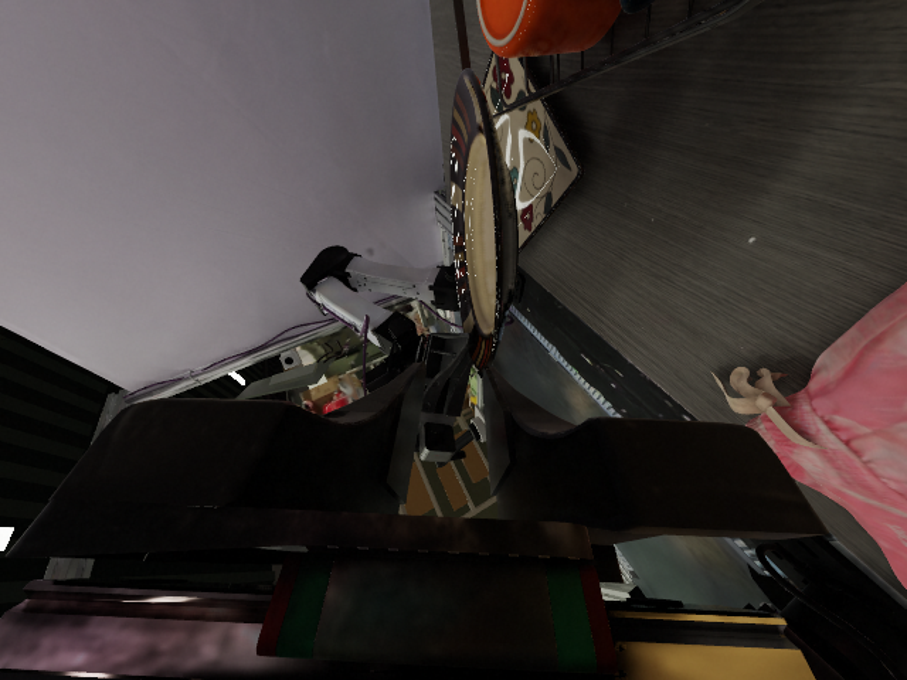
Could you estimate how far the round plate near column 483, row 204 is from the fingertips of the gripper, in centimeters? about 16.6 centimeters
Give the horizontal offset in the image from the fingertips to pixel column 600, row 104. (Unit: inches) 5.5 inches right
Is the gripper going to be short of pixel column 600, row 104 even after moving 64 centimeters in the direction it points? nope
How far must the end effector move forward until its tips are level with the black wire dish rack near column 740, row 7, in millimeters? about 87 millimeters
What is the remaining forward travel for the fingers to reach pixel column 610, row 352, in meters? about 0.167 meters
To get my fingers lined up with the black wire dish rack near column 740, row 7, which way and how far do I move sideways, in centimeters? 10.9 centimeters right
